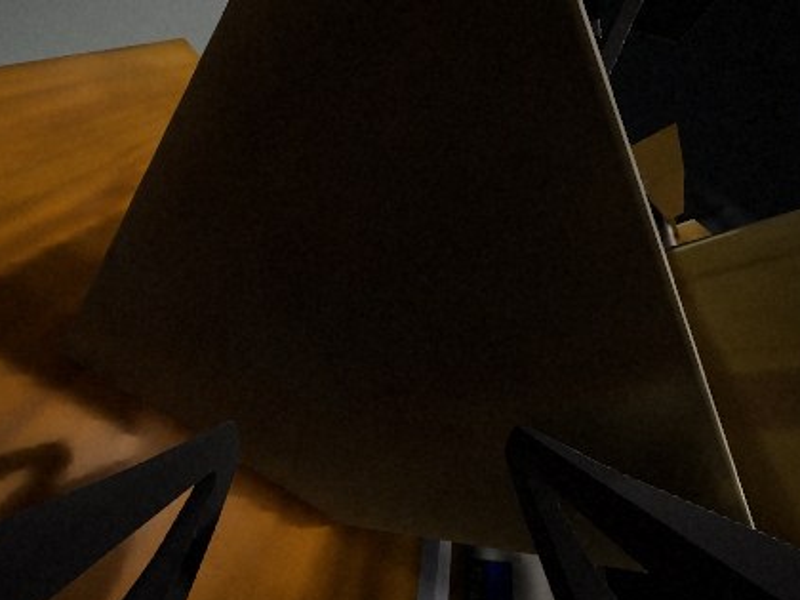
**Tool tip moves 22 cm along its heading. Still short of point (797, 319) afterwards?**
nope

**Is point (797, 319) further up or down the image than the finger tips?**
Point (797, 319) is further up in the image.

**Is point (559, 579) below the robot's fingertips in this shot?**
Yep.

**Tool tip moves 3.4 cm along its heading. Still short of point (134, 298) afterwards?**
nope

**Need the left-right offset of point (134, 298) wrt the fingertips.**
Roughly 3.4 in to the left.

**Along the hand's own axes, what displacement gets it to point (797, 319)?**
It's 13.6 in to the right, 0.5 in down and 5.9 in forward in the gripper's frame.

